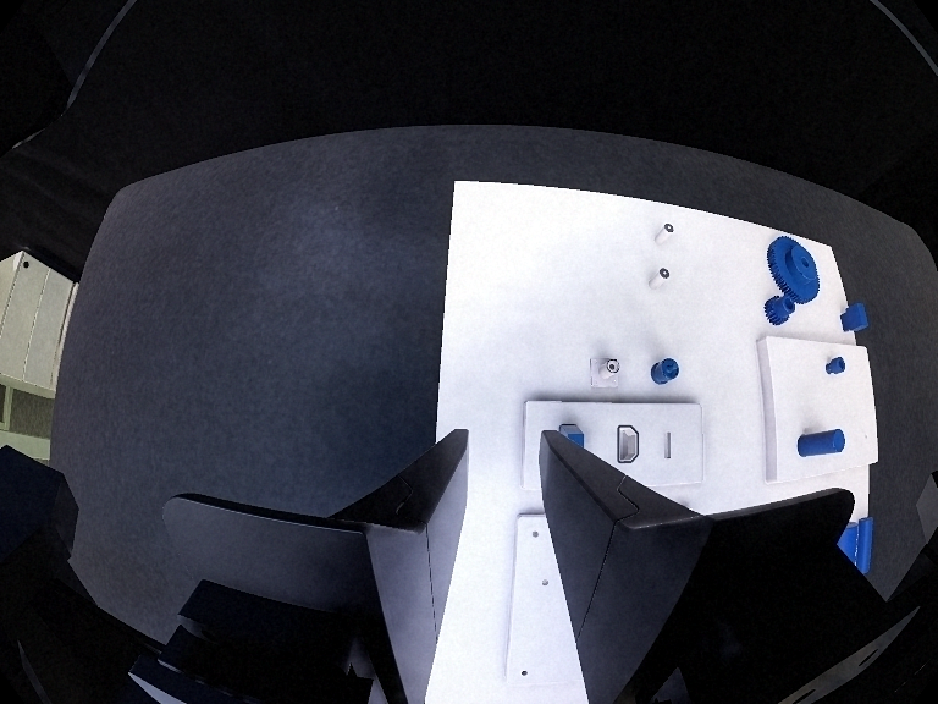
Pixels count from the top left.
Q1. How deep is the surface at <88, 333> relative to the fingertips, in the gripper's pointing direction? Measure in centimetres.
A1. 13.0 cm

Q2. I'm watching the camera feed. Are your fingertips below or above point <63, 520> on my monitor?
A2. above

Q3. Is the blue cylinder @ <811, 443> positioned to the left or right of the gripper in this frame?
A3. right

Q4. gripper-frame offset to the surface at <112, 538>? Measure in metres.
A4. 0.301 m to the left; 0.144 m down; 0.039 m forward

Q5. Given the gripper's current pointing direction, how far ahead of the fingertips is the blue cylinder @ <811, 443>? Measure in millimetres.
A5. 76 mm

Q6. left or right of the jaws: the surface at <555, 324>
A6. right

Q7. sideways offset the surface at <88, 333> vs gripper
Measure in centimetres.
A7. 37.4 cm to the left

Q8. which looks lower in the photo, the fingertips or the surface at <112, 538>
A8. the surface at <112, 538>

